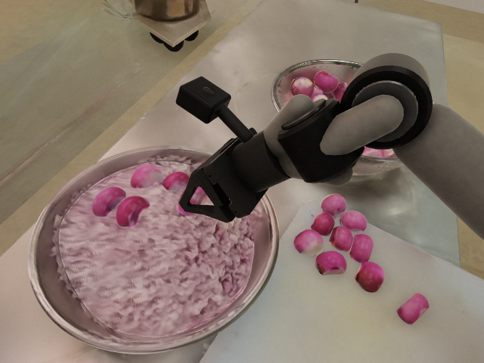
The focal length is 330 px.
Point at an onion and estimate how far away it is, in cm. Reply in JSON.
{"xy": [366, 274], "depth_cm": 49.7}
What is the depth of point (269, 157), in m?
0.310
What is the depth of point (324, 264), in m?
0.504
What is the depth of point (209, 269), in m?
0.405
